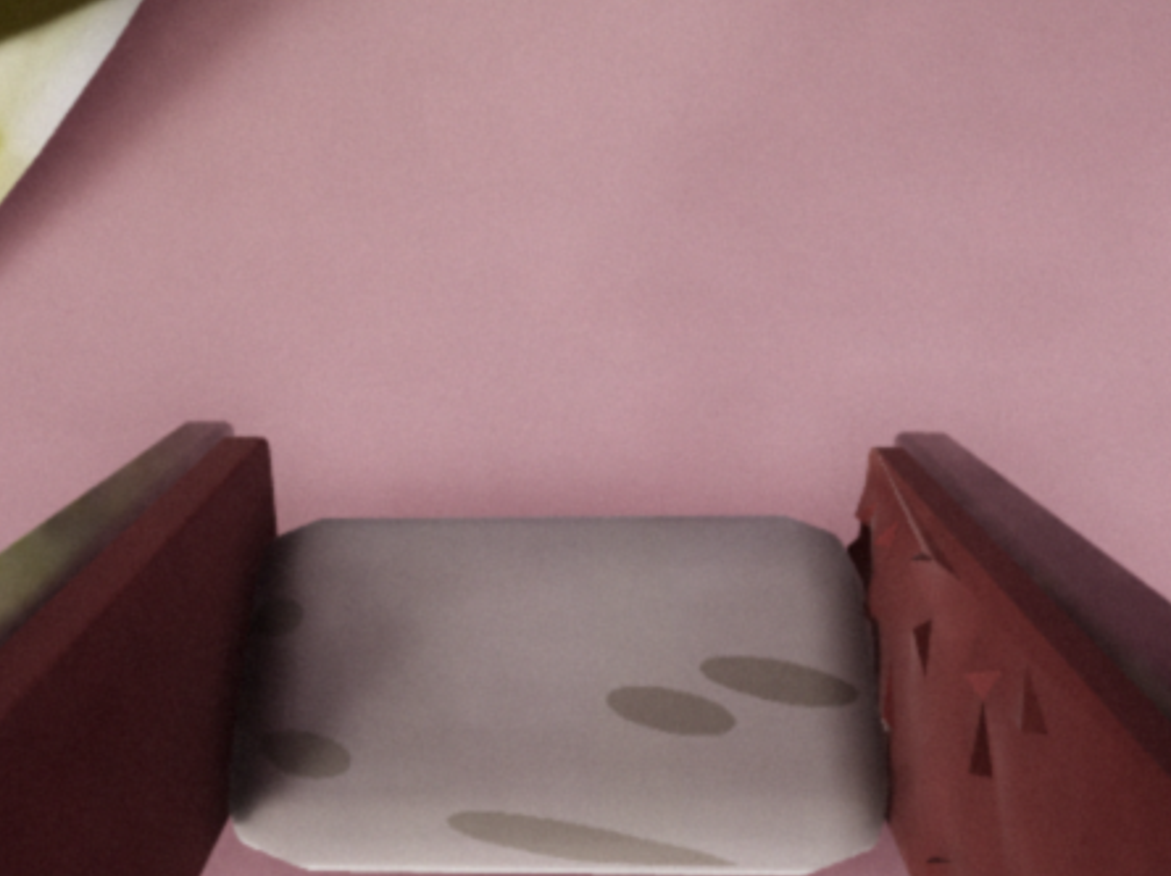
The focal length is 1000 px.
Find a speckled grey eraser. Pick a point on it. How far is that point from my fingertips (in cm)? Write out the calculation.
Where the fingertips would meet: at (555, 574), depth ~ 7.5 cm
Speckled grey eraser: at (532, 637), depth ~ 6.5 cm
Forward = object depth - fingertip depth = 6.5 - 7.5 = -1.0 cm
Right of the fingertips ~ -0.2 cm
Down from the fingertips ~ 0.3 cm
Total distance = sqrt(forward**2 + right**2 + down**2) = sqrt((-1.0)**2 + (-0.2)**2 + 0.3**2) = 1.1 cm
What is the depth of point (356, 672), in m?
0.065
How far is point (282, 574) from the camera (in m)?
0.069
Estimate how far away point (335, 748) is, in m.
0.063
